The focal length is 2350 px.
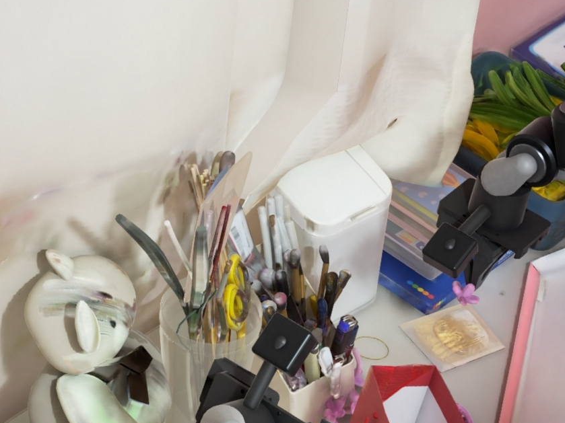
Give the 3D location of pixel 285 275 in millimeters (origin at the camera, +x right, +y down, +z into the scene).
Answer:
(4, 68, 2496)

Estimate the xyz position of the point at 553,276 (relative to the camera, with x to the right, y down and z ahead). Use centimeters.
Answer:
(31.9, 7.6, 276.1)

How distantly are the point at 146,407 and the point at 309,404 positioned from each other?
187 millimetres

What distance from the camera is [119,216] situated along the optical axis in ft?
7.39

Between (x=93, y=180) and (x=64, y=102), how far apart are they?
0.374ft

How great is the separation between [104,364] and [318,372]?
0.864ft

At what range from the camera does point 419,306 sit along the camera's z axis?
2.71m

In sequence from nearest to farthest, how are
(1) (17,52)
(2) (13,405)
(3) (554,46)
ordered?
1. (1) (17,52)
2. (2) (13,405)
3. (3) (554,46)

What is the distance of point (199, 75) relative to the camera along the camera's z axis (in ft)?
7.72

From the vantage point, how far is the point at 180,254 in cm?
229.3

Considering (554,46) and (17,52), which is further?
(554,46)

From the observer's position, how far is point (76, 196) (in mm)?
2359

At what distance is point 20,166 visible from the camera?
2299 mm

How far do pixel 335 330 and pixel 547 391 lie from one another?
0.855 feet

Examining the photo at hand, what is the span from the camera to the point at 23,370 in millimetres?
2525

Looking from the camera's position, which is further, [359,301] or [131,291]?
[359,301]

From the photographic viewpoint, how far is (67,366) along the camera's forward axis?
236.5cm
